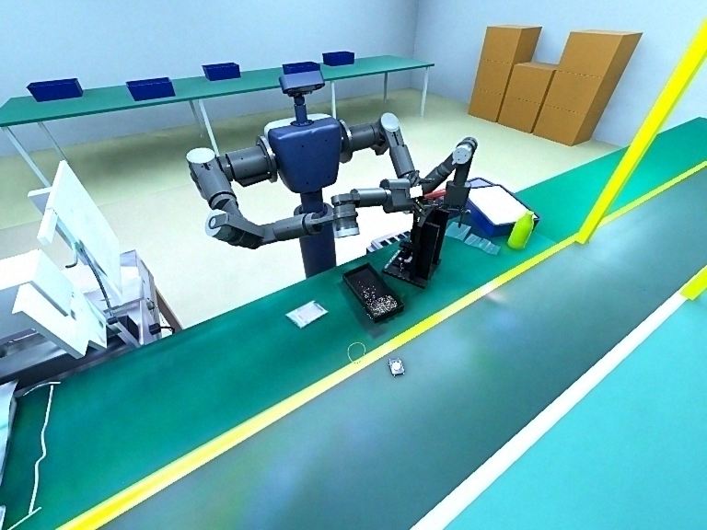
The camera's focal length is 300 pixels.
deeper object, the small white packet seen at column 297, row 316 vs the green bottle seen at column 527, row 222 ... green bottle
the point at column 336, row 525 camera depth (millimeters) ... 601
camera depth of the black press machine seen at column 431, row 242 (millimeters) ... 977
the black tray seen at column 365, row 271 depth (millimeters) ... 1148
the point at column 115, row 478 distance from viewpoint (millimeters) ... 665
z offset the point at column 390, row 133 from the point at column 406, row 496 (millimeters) ... 647
additional distance the point at column 214, row 283 beyond the point at column 13, row 460 (millimeters) ... 1495
